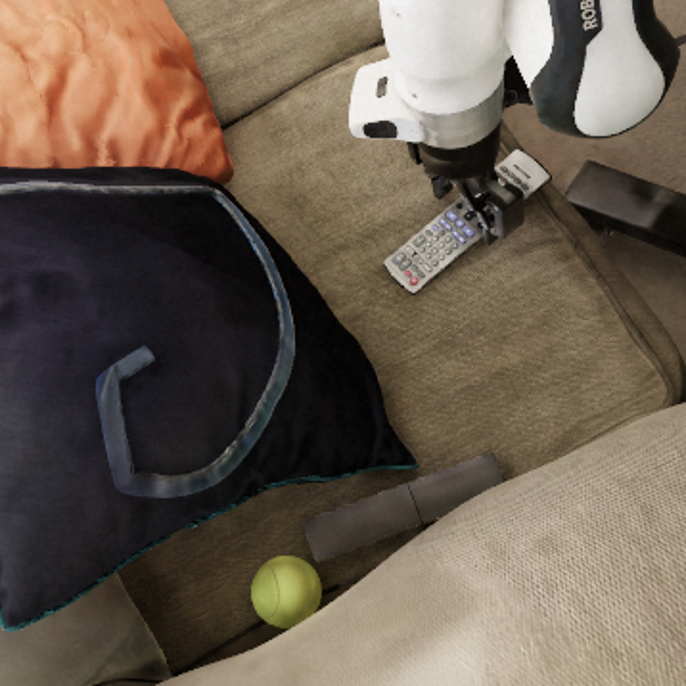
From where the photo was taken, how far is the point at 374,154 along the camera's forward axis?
96.5cm

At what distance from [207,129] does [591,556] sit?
67.7 centimetres

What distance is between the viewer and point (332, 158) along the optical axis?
973 millimetres

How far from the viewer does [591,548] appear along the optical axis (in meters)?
0.53

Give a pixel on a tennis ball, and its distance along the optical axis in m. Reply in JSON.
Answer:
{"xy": [292, 587], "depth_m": 0.772}

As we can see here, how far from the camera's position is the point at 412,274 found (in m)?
0.89

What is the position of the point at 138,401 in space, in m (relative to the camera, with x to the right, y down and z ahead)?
(-0.148, 0.042, 0.619)

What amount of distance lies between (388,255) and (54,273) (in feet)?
1.25

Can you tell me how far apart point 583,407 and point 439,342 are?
0.496ft

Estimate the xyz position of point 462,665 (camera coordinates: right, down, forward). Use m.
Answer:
(0.069, 0.188, 0.509)

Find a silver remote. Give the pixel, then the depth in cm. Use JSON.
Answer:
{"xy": [460, 221], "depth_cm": 89.6}

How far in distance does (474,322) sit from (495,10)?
0.34 m

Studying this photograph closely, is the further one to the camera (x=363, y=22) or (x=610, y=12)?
(x=363, y=22)

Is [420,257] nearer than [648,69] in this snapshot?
No

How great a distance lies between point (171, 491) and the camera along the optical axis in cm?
61.8

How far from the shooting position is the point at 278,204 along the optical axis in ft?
3.16

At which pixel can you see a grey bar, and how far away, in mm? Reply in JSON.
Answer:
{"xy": [393, 504], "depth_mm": 800}

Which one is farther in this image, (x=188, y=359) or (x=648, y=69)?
(x=188, y=359)

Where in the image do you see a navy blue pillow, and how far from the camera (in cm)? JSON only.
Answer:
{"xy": [58, 386], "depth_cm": 60.0}

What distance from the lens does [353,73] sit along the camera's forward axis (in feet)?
3.34

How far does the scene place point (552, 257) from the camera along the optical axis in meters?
0.88
